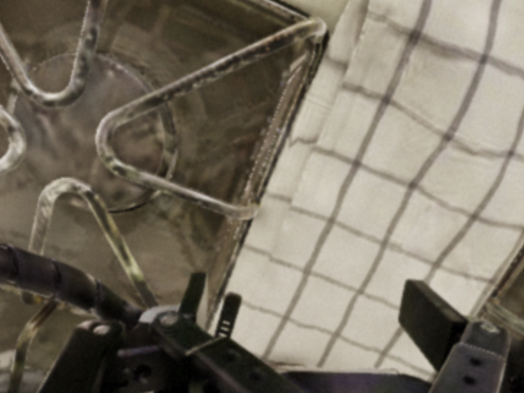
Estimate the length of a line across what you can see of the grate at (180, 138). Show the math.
Physical span ≈ 9.4 cm
Edge pixels: (112, 111), (271, 174)
Span in the image = √((271 − 112)² + (174 − 111)²) = 171 px
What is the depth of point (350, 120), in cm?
20.7
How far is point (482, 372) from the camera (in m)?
0.085
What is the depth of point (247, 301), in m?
0.245
